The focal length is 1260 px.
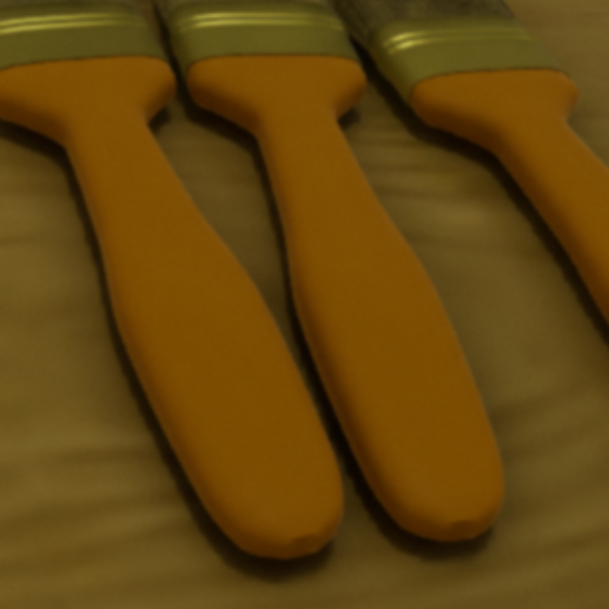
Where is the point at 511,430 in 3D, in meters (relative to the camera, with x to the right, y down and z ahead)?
(0.031, 0.019, 0.190)

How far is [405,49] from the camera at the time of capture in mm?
258

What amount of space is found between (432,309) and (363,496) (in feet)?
0.107

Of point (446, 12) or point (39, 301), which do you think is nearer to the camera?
point (39, 301)

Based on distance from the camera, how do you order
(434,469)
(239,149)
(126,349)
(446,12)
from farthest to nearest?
(446,12) > (239,149) > (126,349) > (434,469)

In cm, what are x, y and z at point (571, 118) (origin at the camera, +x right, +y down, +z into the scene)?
(5.7, -4.0, 26.7)

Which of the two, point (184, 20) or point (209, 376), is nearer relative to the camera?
point (209, 376)

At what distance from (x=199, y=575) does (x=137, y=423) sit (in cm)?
2.8

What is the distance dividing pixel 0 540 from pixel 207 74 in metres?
0.111

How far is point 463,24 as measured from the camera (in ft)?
0.881

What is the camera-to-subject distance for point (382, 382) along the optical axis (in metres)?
0.179

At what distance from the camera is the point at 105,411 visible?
0.182 meters

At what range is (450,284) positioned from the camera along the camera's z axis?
0.709 feet

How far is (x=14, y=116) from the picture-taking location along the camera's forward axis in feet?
0.752

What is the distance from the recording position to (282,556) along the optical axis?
16.0cm

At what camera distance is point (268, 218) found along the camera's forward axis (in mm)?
224

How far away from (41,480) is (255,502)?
0.101 ft

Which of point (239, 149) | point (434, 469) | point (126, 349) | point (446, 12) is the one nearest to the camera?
point (434, 469)

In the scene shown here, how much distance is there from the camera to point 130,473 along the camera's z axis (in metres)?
0.173

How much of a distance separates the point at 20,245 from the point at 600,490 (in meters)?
0.100

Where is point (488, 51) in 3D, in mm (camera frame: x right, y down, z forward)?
(38, -53, 260)

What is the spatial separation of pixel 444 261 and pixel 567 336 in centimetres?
2.6
